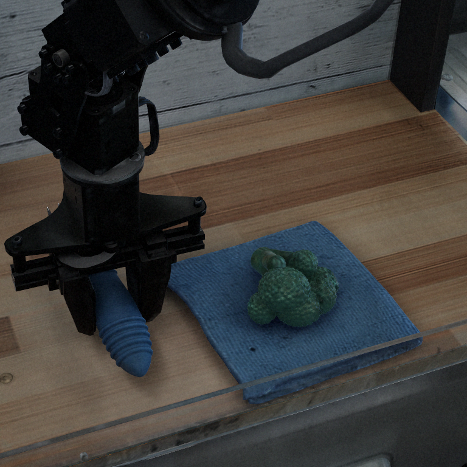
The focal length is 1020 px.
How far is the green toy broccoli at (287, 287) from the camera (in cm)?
56.1
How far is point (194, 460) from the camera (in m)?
0.574
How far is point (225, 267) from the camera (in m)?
0.594
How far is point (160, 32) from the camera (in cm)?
35.7
